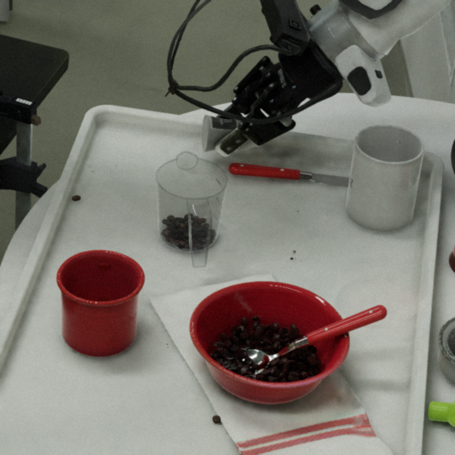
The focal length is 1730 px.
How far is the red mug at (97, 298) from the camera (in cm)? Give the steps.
Actual span ≈ 11.3 cm
Endpoints: (88, 355), (105, 250)
Span in the image = √((105 − 88)² + (355 − 250)²) = 106 px
Distance = focal length × actual span / span in the image = 1730 × 11.3 / 106 = 184.4 cm
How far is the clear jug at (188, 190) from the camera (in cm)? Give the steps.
Actual span ≈ 11.1 cm
Endpoints: (177, 250), (196, 155)
Span in the image = √((196 − 177)² + (250 − 155)²) = 97 px
Distance = focal length × actual span / span in the image = 1730 × 11.1 / 97 = 198.0 cm
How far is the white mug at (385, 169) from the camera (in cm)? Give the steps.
Actual span ≈ 12.6 cm
Endpoints: (377, 230), (392, 125)
Span in the image = √((392 − 377)² + (230 − 125)²) = 106 px
Distance = focal length × actual span / span in the image = 1730 × 12.6 / 106 = 205.6 cm
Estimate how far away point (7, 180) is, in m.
2.07
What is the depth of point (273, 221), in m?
2.02
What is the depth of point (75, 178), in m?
2.05
